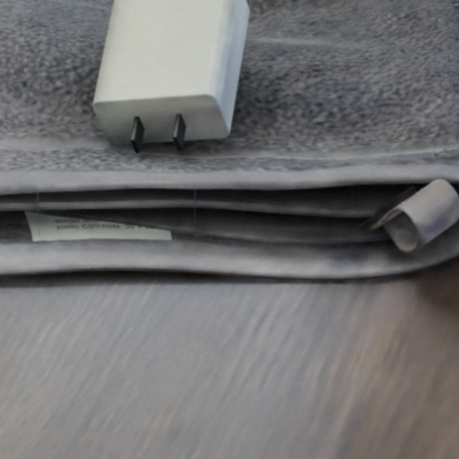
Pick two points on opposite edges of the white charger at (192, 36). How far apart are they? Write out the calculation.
Real span ≈ 4.0 cm
Edge pixels: (109, 22), (244, 45)
Apparent span = √((244 - 109)² + (45 - 22)²) = 137 px
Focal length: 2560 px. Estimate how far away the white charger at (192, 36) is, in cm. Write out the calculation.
Distance = focal length × real span / apparent span = 2560 × 4.0 / 137 = 74.7 cm
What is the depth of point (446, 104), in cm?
75.0
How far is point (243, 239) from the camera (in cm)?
72.0
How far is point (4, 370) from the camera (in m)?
0.670
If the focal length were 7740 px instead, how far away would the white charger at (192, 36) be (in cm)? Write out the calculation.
Distance = focal length × real span / apparent span = 7740 × 4.0 / 137 = 226.0 cm
